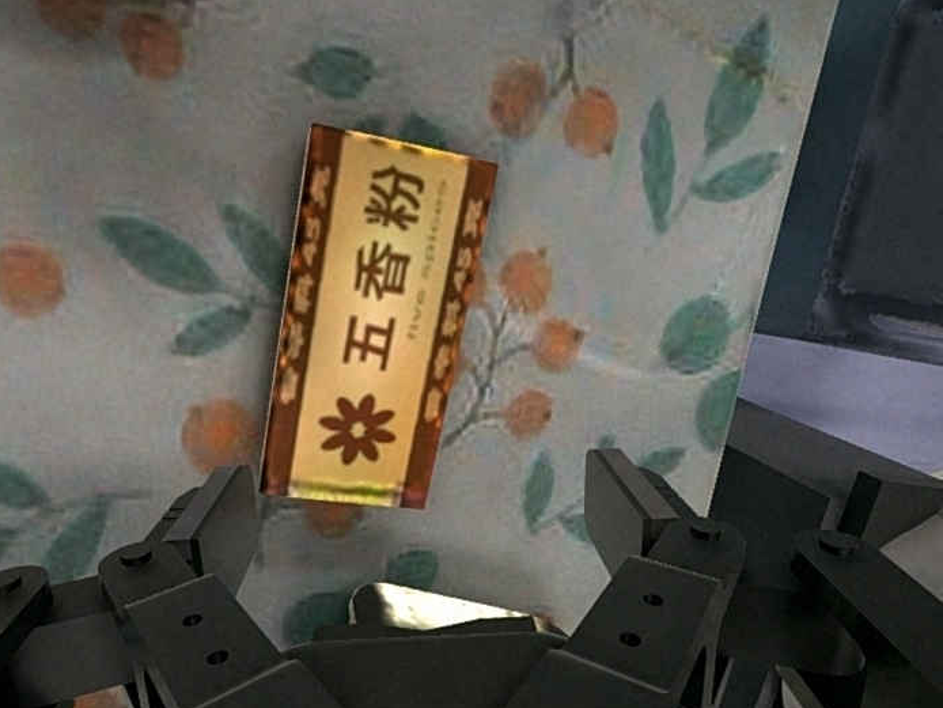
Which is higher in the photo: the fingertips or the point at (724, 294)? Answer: In the photo, the point at (724, 294) appears higher than the fingertips.
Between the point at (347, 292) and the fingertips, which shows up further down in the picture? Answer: In the picture, the fingertips appear further down.
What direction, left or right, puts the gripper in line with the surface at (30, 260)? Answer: Going by the photo, left.
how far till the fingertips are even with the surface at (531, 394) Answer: Still 0.089 m.
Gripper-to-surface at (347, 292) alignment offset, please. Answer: Needs 0.022 m to the left and 0.041 m up to point at the surface at (347, 292).
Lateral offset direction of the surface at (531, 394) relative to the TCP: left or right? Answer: Easy: right.
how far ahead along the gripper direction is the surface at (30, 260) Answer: 0.058 m.
